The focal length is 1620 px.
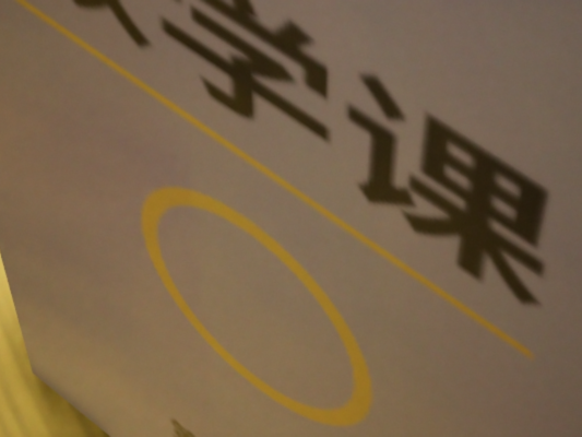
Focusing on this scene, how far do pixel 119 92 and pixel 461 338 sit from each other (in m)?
0.071

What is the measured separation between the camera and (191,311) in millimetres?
309

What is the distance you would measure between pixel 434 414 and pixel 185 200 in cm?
5.6

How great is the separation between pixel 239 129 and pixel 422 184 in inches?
1.48

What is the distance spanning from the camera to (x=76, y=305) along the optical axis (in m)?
0.353

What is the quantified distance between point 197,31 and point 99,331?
0.131 m

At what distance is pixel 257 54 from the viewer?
0.752ft

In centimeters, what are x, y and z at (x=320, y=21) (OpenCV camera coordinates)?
(0.4, -2.6, 21.2)

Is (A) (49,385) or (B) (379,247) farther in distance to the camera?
(A) (49,385)

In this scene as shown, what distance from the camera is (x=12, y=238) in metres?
0.353

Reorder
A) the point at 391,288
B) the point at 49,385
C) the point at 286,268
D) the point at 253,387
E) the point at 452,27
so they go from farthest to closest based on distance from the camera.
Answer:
the point at 49,385
the point at 253,387
the point at 286,268
the point at 391,288
the point at 452,27

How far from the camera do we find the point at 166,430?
36.7 cm

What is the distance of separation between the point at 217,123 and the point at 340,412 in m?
0.067

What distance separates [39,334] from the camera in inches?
15.15

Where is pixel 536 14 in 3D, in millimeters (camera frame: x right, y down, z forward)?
(27, -23, 181)

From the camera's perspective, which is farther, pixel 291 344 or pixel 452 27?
pixel 291 344

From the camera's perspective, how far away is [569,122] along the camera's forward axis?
190 mm

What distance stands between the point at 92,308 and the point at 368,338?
100mm

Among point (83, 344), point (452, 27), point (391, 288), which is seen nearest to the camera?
point (452, 27)

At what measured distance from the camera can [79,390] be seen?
392 mm

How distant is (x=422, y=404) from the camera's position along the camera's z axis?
0.267 meters

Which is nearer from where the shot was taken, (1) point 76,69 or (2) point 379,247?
(2) point 379,247

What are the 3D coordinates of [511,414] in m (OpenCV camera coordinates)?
(0.034, 0.030, 0.247)
